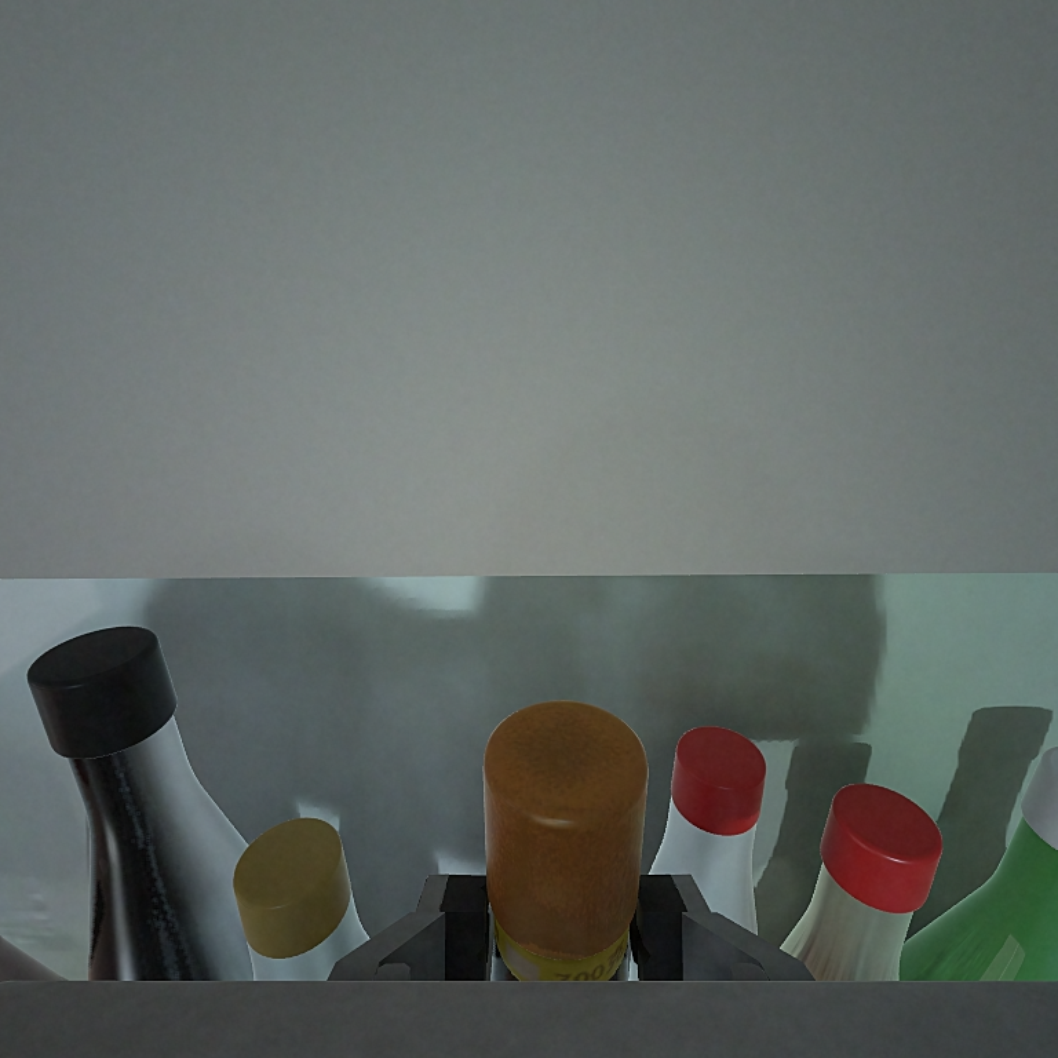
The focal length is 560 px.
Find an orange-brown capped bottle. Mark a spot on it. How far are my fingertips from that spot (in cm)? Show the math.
Where the fingertips would meet: at (558, 901), depth ~ 13.5 cm
Orange-brown capped bottle: at (561, 869), depth ~ 9.9 cm
Forward = object depth - fingertip depth = 9.9 - 13.5 = -3.6 cm
Right of the fingertips ~ -0.2 cm
Down from the fingertips ~ -3.0 cm
Distance = sqrt(forward**2 + right**2 + down**2) = sqrt((-3.6)**2 + (-0.2)**2 + (-3.0)**2) = 4.7 cm
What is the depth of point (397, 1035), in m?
0.07
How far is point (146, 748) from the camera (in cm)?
15.6
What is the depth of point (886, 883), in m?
0.16
